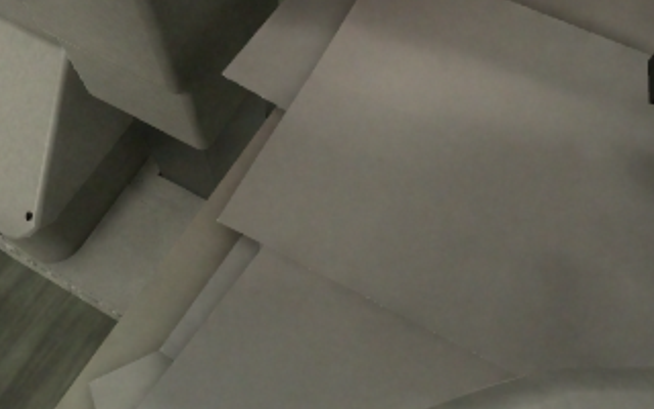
Operator: Find out if the point at (285, 56) is farther than 0.5 metres from the camera
Robot: no
Operator: Give me the range from the camera to the point at (199, 31). Report lengths in meters. No need to be exact. Reply in plain English.
Robot: Roughly 0.49 metres.
Operator: Check: the point at (129, 256) nearer than 0.5 metres to camera?
Robot: no
Operator: Not the pixel distance, the real one: how far is the point at (285, 56) from the point at (370, 1)? Report lengths in meters. No need to be exact. Reply in plain English.
Robot: Somewhere around 0.06 metres.
Operator: Compute the depth of the point at (25, 84) in camera coordinates. Report lengths in meters. No need to be exact. Reply in plain English.
Robot: Around 0.71 metres.
Operator: Does the gap between the lens and the point at (434, 354) exceed 0.4 metres?
Robot: no
